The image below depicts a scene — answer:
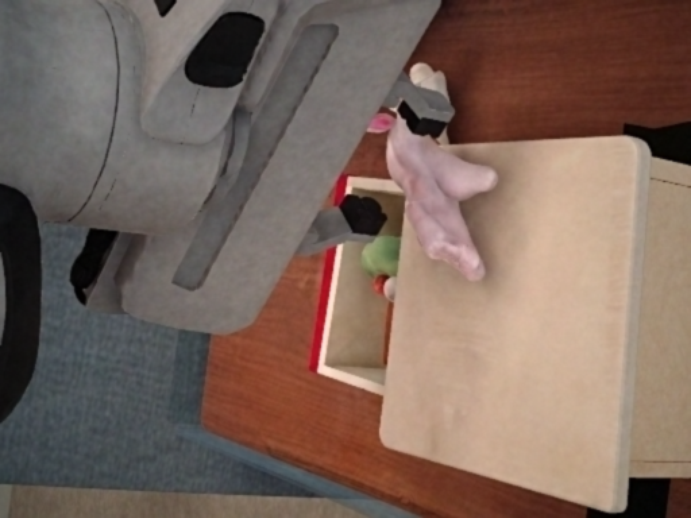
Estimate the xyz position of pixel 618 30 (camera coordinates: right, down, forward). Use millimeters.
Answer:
(143, -120, 617)

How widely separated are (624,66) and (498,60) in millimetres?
98

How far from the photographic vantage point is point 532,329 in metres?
0.503

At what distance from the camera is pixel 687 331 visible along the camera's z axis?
0.496 meters

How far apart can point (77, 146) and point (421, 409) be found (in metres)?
0.220

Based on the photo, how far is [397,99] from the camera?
50.4cm

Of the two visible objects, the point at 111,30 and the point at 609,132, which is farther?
the point at 609,132

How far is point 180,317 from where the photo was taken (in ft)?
1.763

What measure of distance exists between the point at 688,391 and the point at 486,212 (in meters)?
0.118

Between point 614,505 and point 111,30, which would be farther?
point 614,505

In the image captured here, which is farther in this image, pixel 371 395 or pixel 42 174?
pixel 371 395

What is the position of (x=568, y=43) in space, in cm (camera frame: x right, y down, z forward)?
(12.2, -11.8, 64.6)

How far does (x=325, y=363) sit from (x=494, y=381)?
158 mm

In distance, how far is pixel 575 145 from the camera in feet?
1.620

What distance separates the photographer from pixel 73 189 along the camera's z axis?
0.429 metres

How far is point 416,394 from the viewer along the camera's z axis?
1.841ft

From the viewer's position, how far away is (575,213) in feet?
1.606
